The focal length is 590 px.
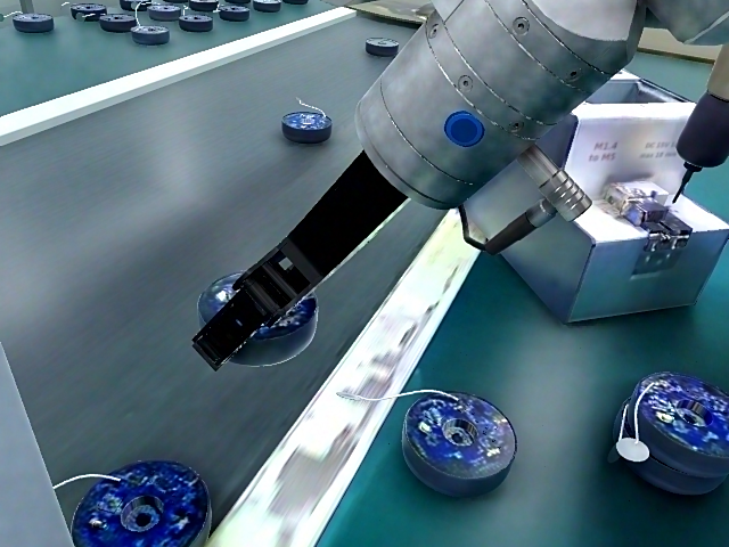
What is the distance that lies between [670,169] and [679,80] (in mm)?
791

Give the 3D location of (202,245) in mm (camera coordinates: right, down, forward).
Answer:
(-147, -25, 538)

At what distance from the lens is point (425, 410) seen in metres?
0.353

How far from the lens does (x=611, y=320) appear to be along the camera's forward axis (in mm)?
475

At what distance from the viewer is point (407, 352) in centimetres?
42.1

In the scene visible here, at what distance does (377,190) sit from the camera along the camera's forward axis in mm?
227

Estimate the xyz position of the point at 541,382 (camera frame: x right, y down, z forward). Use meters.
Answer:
(0.122, 0.075, 0.409)

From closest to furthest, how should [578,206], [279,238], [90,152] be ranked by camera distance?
[578,206] → [279,238] → [90,152]

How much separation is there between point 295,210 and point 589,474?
37.6cm

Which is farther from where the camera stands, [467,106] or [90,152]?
[90,152]

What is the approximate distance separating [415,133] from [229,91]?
0.767 meters

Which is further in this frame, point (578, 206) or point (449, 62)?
point (578, 206)

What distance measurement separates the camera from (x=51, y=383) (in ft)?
1.270

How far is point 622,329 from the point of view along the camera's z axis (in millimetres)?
466

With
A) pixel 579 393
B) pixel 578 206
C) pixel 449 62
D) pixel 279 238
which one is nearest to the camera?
pixel 449 62

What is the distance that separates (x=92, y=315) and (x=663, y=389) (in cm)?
39.6

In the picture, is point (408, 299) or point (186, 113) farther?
point (186, 113)

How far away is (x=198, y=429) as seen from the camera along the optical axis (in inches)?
14.40

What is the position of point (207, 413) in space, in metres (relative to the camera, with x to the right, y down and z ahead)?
(-0.100, 0.089, 0.377)

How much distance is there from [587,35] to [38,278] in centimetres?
45.7

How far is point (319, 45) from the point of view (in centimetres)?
117.5

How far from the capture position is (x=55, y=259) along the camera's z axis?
1.648 ft

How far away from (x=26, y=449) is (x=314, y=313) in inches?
8.63
